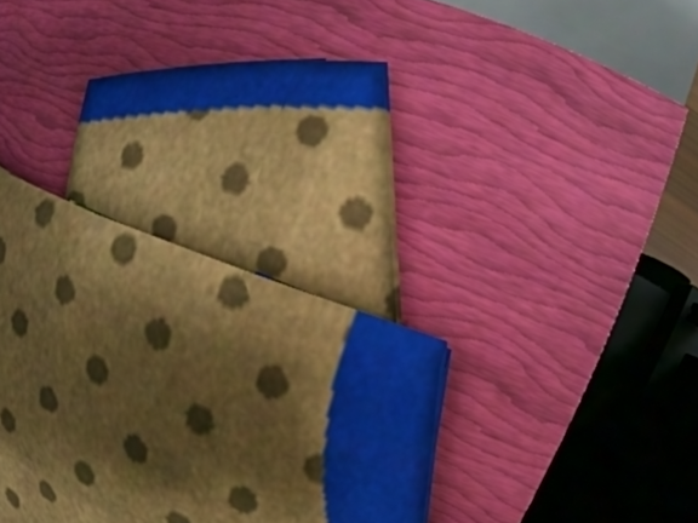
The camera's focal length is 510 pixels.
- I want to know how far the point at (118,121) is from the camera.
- 0.142 metres.
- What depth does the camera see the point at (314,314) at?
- 0.122 metres.
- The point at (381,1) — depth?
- 0.132 metres.
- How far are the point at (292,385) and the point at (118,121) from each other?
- 0.095 metres.
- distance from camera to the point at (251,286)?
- 0.125 metres.
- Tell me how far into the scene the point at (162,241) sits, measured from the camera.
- 0.131 metres.
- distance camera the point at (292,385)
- 0.122 metres.
